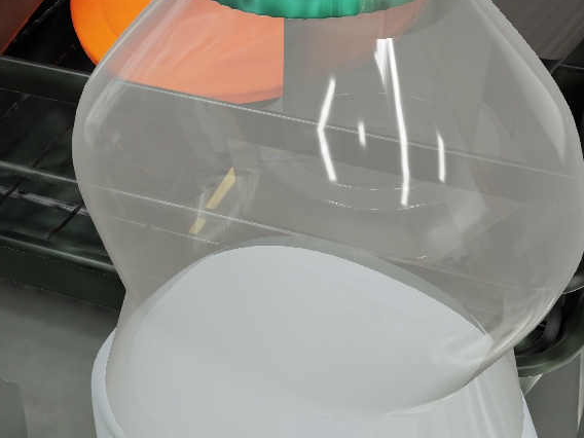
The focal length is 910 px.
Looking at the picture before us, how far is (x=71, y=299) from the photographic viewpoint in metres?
0.344

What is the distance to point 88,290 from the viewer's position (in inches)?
12.14

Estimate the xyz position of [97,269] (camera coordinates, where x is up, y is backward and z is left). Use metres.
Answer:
(-0.016, -0.285, 0.061)

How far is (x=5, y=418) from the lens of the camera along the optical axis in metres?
0.106

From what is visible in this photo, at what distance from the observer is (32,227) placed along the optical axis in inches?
13.52

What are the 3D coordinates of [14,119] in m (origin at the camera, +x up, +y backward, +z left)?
(0.044, -0.401, 0.123)

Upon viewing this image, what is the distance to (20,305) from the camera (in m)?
0.341

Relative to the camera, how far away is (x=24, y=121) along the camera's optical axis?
1.311 ft

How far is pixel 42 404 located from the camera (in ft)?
1.002

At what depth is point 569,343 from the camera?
0.866ft

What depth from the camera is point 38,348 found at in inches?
12.79
